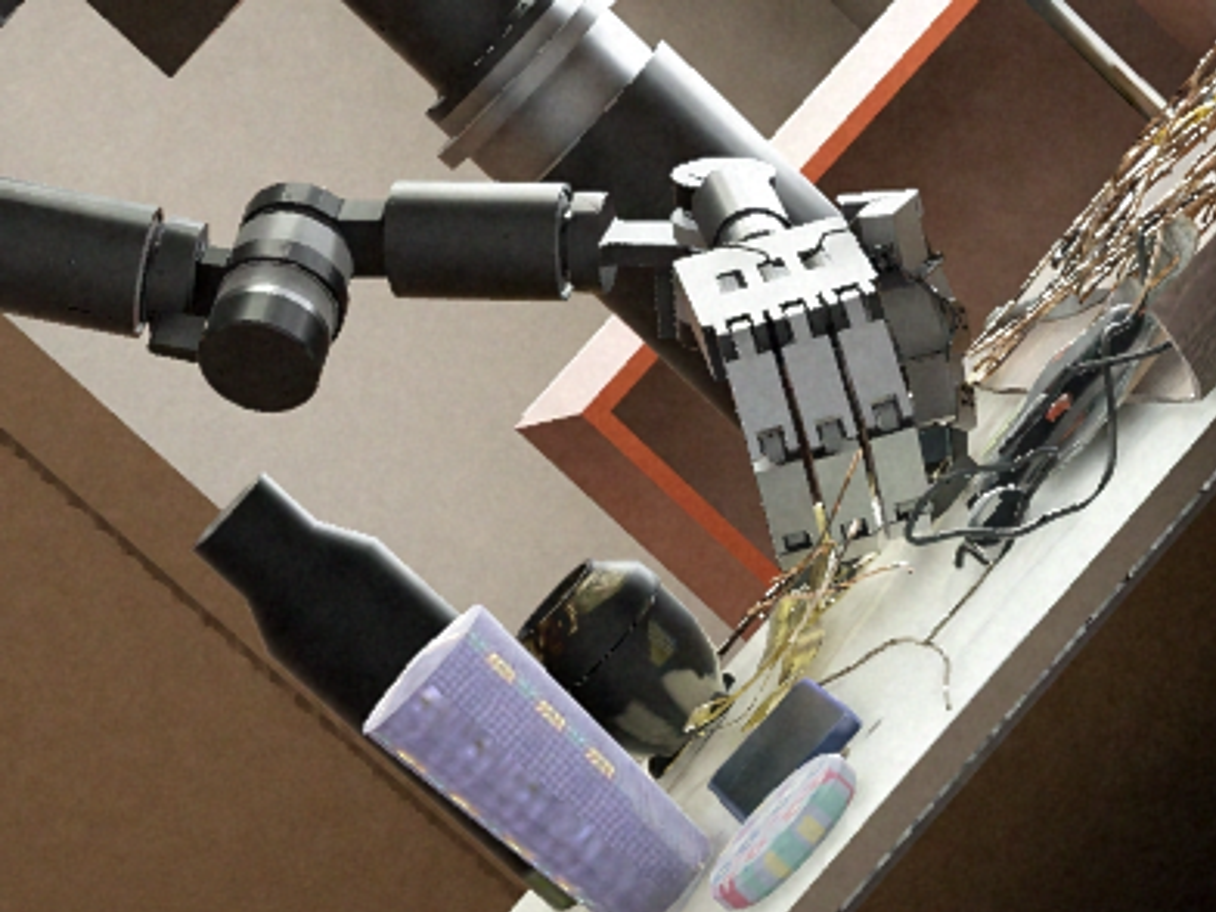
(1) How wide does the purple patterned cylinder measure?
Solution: Approximately 0.08 meters.
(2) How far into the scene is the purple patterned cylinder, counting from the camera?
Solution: Approximately 2.22 meters.
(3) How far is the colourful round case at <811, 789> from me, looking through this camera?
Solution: Approximately 2.10 meters.
